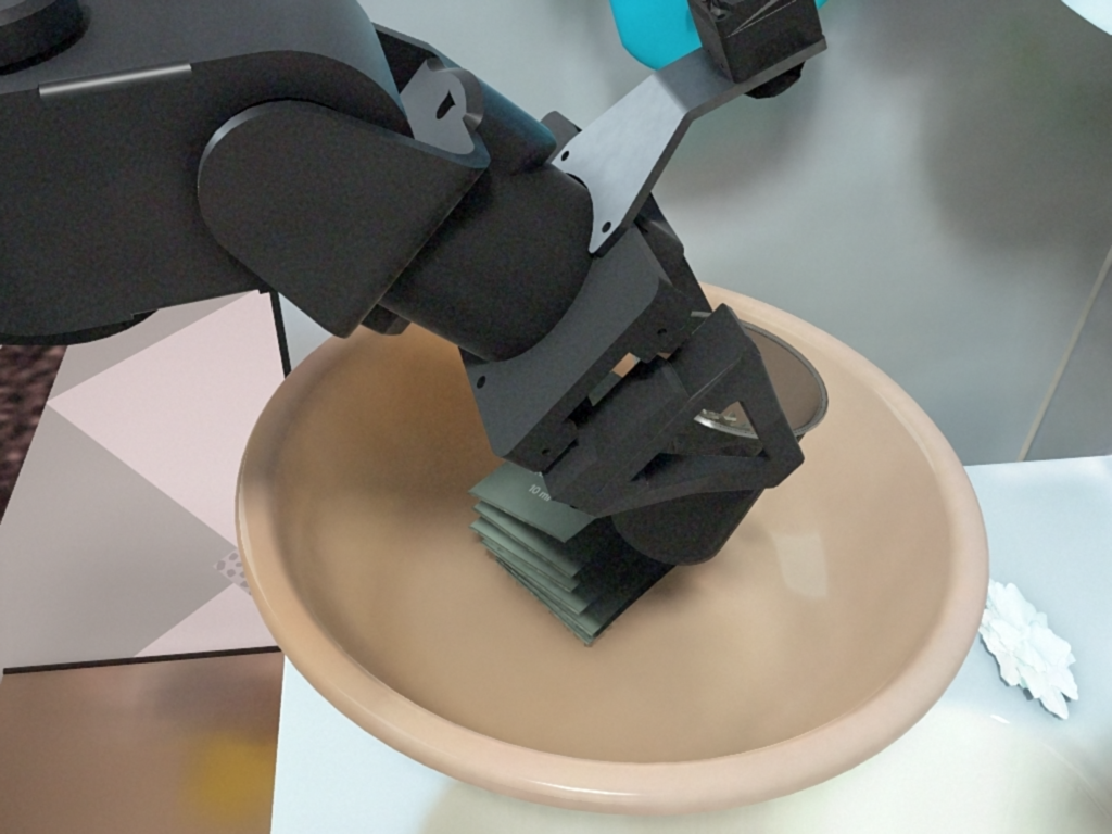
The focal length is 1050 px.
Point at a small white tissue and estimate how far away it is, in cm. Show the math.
Location: (1015, 621)
Edge pixels: (1001, 669), (1051, 630)
Apparent span = sqrt((1051 - 1001)**2 + (669 - 630)**2) = 63 px
Real span ~ 3.0 cm
Distance from the camera = focal length * real span / apparent span = 1050 * 3.0 / 63 = 50.0 cm
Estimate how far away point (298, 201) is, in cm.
22.7
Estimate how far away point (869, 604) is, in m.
0.462
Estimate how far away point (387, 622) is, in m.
0.480
